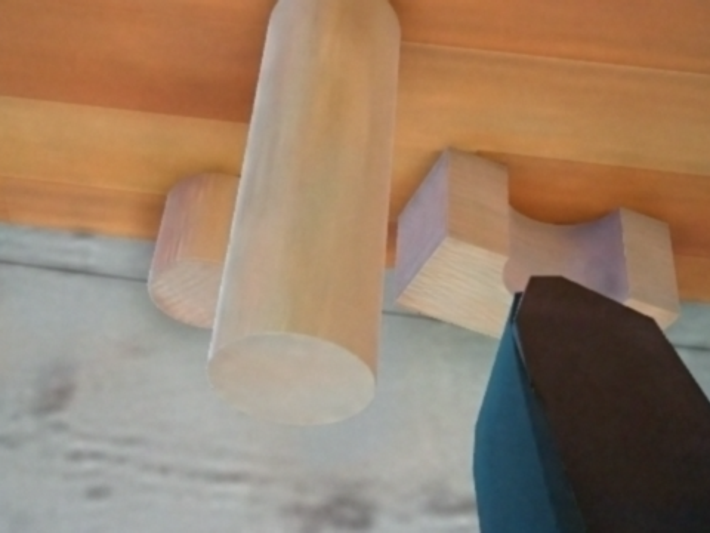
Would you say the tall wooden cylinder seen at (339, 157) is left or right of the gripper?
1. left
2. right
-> 2.
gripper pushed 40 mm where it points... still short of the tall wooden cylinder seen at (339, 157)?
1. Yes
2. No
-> 1.
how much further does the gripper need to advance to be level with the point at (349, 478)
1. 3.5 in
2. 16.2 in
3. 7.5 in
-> 1.
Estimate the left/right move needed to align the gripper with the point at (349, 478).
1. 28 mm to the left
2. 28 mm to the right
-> 2.
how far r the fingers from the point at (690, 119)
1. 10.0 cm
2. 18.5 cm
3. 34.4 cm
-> 2.
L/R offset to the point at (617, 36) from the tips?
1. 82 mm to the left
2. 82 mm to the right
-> 2.
